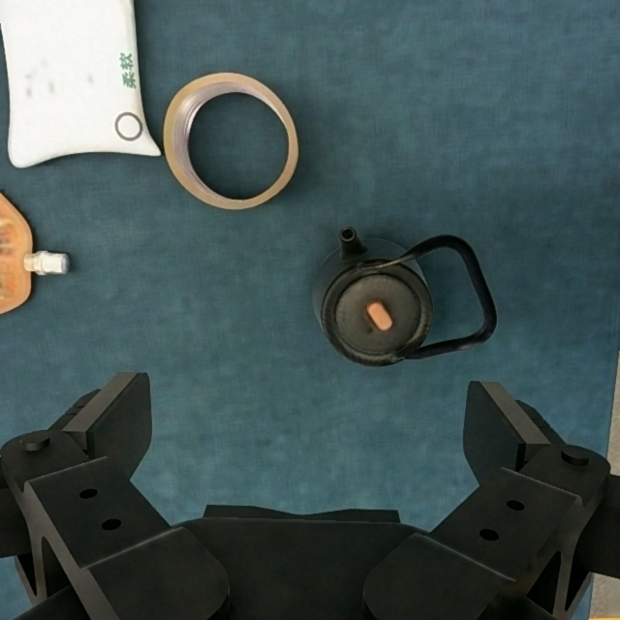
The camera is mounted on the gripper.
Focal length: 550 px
The front-to-back separation from the black kettle seen at column 354, row 262 back to point column 32, row 324 is 0.08 meters.
From where the picture was taken, point column 46, row 216 is about 0.43 meters away.
Point column 239, row 379 appears at a camera distance of 0.47 meters.
